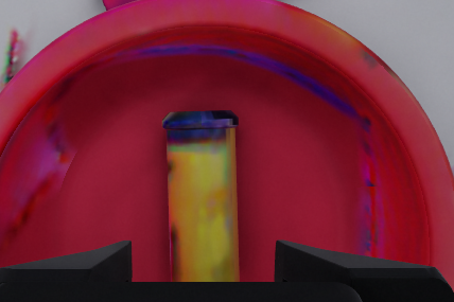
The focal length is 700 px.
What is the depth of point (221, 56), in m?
0.275
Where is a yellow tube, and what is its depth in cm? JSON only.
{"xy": [192, 205], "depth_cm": 26.8}
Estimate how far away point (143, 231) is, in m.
0.297
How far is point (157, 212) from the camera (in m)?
0.297
